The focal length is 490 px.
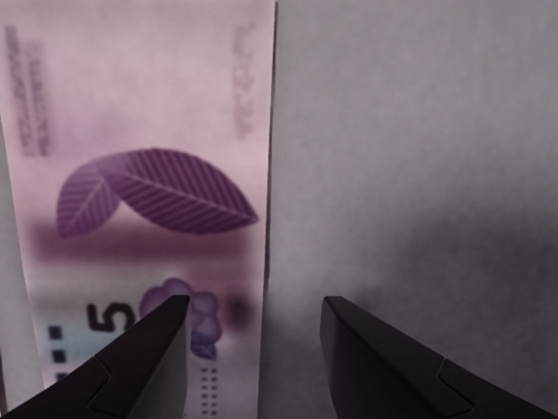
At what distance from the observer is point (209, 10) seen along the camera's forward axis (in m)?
0.11

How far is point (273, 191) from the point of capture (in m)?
0.13

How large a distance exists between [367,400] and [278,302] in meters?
0.06

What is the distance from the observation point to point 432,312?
5.83 inches

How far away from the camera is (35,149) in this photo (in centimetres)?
11.5

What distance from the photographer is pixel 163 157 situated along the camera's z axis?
12.0 centimetres

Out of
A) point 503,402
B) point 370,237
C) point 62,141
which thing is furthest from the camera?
point 370,237

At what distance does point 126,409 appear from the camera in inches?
2.32

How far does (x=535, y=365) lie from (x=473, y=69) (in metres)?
0.10

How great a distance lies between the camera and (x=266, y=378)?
0.483 feet

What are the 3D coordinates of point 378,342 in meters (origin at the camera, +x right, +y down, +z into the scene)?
(0.017, 0.023, 0.084)

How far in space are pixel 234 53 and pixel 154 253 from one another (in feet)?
0.17

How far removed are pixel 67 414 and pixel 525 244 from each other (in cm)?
13.0

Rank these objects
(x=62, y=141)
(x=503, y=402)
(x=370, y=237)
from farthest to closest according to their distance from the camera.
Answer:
(x=370, y=237) > (x=62, y=141) > (x=503, y=402)

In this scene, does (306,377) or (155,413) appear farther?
(306,377)

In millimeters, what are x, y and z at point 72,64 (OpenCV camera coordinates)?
(-47, -33, 110)

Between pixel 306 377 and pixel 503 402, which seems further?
pixel 306 377

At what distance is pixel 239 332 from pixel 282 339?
0.01 metres

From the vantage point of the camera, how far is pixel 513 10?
12.4 cm

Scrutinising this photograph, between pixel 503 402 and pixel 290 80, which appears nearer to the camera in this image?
pixel 503 402

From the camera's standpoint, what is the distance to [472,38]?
0.12 m

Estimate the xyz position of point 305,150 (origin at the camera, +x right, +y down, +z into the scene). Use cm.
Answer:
(0.6, -1.5, 12.7)

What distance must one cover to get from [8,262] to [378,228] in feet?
0.33
